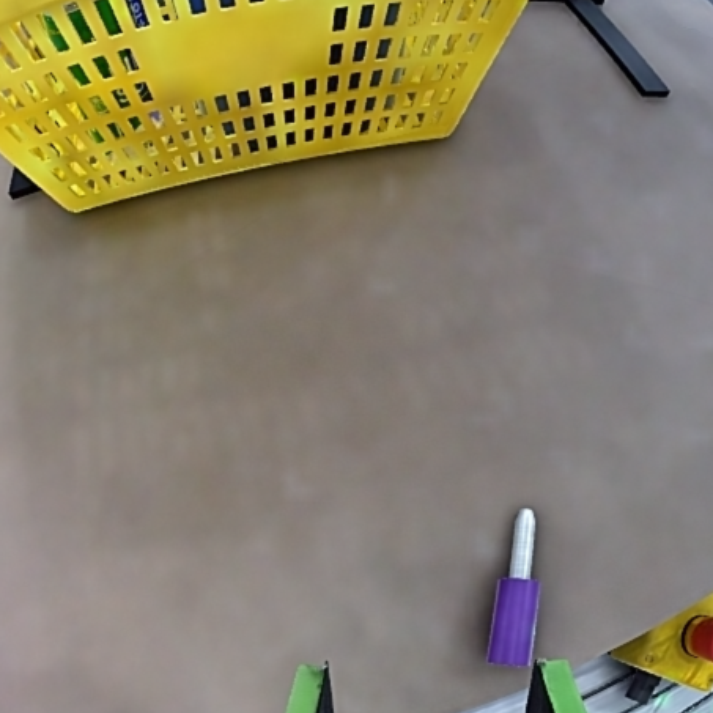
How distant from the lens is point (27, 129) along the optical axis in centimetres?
22.2

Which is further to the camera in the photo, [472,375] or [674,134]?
[674,134]

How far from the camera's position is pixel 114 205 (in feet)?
1.033

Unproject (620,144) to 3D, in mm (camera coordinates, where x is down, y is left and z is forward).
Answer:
(-164, -204, 343)

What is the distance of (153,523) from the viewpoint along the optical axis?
0.798ft

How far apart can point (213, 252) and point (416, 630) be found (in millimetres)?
236

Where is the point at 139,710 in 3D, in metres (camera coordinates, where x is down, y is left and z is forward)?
(0.179, 0.113, 0.207)

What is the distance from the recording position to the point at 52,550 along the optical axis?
0.235 meters

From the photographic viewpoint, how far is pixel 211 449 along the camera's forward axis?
0.847ft

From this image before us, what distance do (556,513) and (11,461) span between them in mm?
301

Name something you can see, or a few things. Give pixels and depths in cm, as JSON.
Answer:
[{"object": "pin", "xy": [517, 638], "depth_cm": 20.3}, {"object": "yellow shopping basket", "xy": [257, 41], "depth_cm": 21.5}]

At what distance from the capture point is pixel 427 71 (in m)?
0.262

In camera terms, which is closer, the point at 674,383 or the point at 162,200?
the point at 674,383

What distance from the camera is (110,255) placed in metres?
0.300

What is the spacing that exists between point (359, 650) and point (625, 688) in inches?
9.76

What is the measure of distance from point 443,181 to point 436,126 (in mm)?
39

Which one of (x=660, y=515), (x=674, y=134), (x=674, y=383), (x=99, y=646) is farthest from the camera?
(x=674, y=134)

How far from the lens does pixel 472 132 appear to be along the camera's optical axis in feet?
1.116
